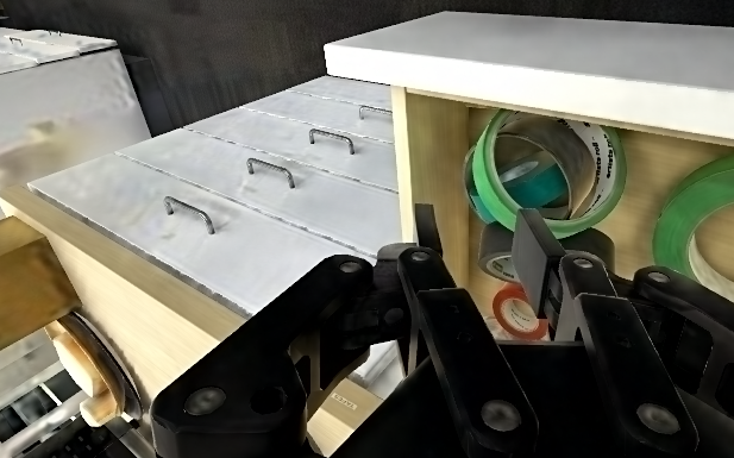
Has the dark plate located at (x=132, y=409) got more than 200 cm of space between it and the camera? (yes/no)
No.
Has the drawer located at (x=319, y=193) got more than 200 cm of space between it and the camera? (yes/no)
No.
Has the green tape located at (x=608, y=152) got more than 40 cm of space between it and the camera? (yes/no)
No.
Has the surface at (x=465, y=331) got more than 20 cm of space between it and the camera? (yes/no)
No.
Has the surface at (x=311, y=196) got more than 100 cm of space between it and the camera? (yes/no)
No.
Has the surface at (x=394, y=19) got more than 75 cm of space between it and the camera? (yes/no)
Yes.
